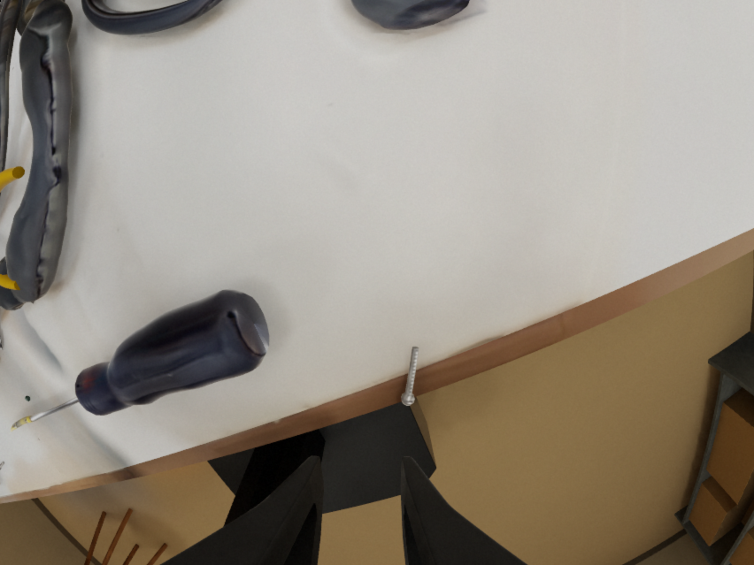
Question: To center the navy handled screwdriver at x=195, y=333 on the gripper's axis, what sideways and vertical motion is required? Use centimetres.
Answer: Left by 5.6 centimetres, up by 3.9 centimetres.

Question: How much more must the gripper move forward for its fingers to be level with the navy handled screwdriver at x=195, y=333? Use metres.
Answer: 0.019 metres.

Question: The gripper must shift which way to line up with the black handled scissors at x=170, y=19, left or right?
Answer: Left.

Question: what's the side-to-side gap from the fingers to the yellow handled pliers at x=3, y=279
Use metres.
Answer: Left by 0.175 metres.

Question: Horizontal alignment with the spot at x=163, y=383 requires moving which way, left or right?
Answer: Left.

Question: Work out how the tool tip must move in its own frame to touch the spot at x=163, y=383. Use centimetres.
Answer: Left by 7.5 centimetres, up by 2.0 centimetres, forward by 1.9 centimetres.

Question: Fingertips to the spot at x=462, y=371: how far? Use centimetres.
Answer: 6.5 centimetres.

